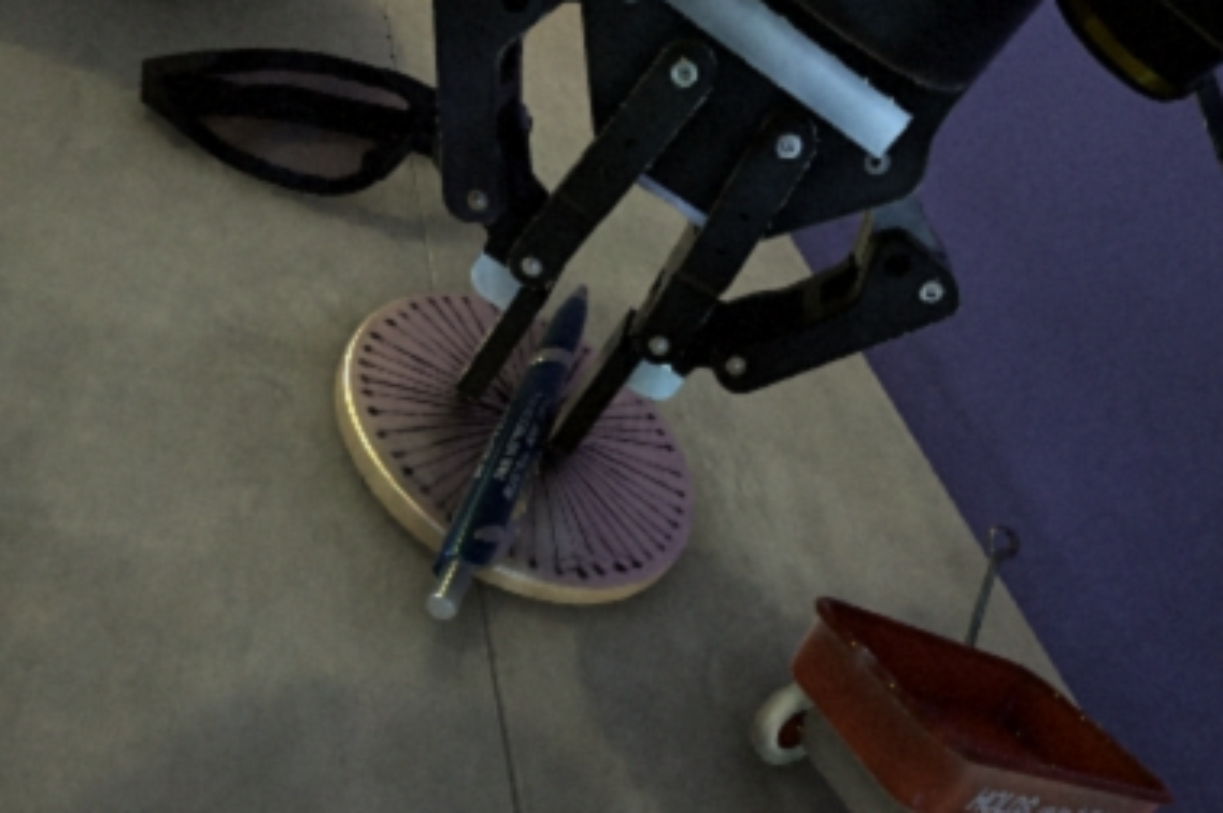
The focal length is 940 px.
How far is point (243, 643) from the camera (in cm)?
17.1
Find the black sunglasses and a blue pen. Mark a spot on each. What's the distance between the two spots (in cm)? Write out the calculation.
Black sunglasses: pixel (266, 114), depth ≈ 26.6 cm
Blue pen: pixel (505, 462), depth ≈ 21.7 cm
Gap across the image ≈ 12.0 cm
Depth gap = 26.6 − 21.7 = 4.9 cm
Straight-line distance = √(gap across the image² + depth gap²) = √(12.0² + 4.9²) = 13.0 cm
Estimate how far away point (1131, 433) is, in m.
0.35
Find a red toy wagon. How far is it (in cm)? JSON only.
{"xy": [960, 756], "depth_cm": 17.1}
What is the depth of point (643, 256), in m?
0.39
